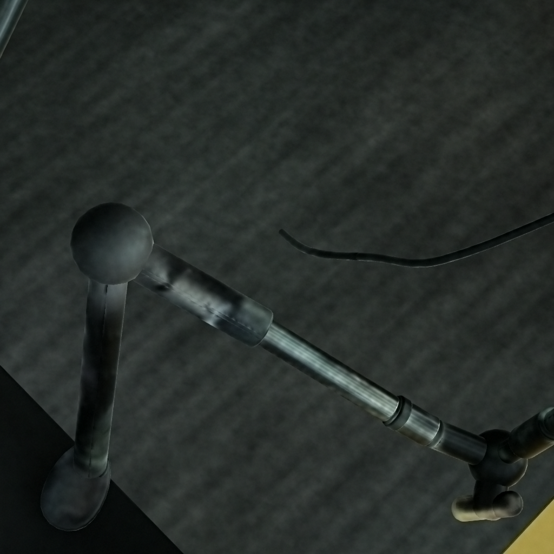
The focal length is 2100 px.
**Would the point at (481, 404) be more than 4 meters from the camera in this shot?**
No.

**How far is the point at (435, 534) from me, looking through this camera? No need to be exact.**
Approximately 2.1 meters.

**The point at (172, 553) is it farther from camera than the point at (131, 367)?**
No.

